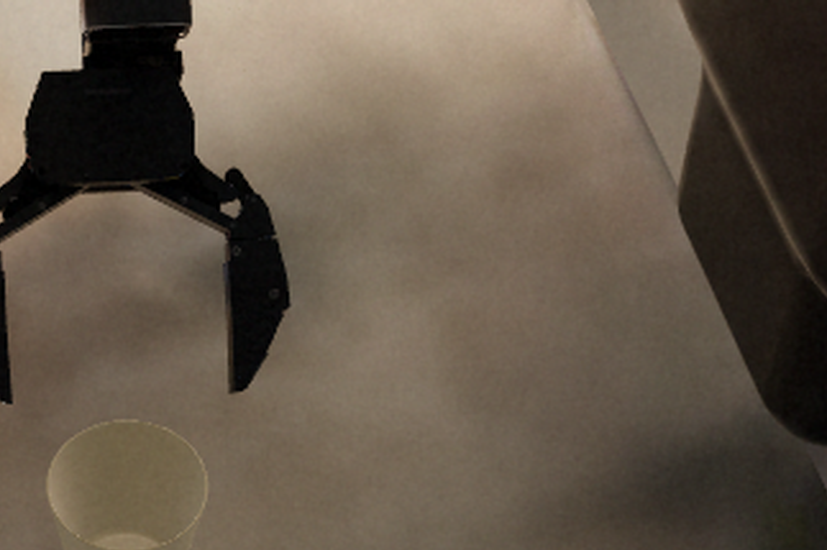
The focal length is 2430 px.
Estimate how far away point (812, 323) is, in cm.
105.4
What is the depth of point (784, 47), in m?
0.944
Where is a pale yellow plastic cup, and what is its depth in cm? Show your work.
Location: (119, 543)
Edge pixels: (46, 493), (191, 540)
Size in the image = √((191 − 46)² + (540 − 493)²) = 152 px
Physical size ≈ 7.5 cm
Distance from the camera = focal length × physical size / size in the image = 2430 × 7.5 / 152 = 119.9 cm
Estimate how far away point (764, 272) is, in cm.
108.3
